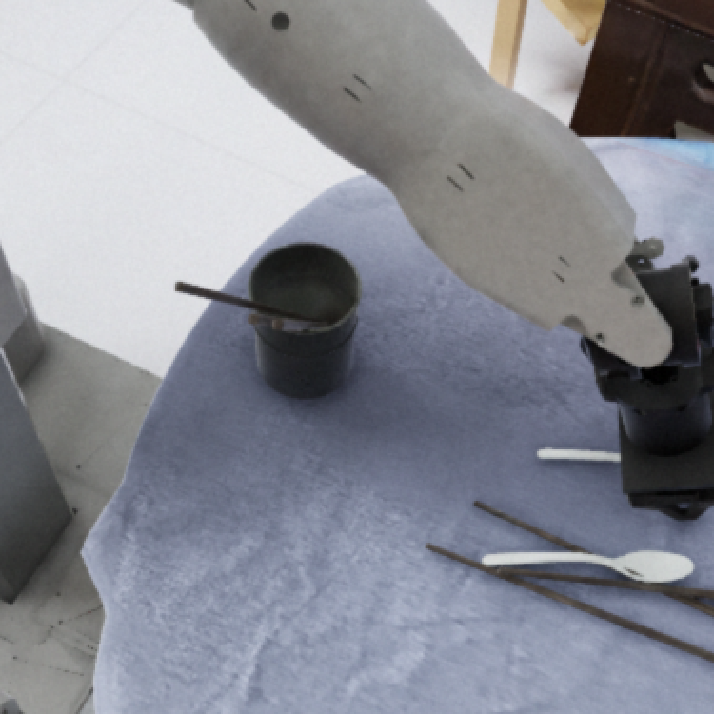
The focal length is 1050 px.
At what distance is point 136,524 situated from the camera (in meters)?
0.765

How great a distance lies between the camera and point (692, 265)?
0.627 metres

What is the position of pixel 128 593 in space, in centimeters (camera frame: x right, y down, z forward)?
(-16.1, 16.6, 73.7)

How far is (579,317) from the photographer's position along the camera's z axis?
0.593 m

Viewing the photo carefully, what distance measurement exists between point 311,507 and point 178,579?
0.110m

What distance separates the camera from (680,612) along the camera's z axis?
74.8 centimetres

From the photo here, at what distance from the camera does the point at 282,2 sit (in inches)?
22.48

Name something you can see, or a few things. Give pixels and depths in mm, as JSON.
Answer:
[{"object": "dark brown chopstick", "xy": [450, 555], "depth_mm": 758}, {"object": "white spoon", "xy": [667, 566], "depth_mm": 761}]

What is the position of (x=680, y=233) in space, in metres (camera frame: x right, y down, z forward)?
(0.287, -0.109, 0.938)

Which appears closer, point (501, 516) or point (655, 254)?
point (655, 254)

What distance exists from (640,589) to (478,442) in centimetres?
16.1

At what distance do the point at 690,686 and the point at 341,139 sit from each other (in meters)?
0.437

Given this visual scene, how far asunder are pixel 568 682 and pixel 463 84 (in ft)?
1.327

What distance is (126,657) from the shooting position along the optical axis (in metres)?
0.712

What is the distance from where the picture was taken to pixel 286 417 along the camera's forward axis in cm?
82.0

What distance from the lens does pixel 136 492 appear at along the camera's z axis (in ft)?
2.557
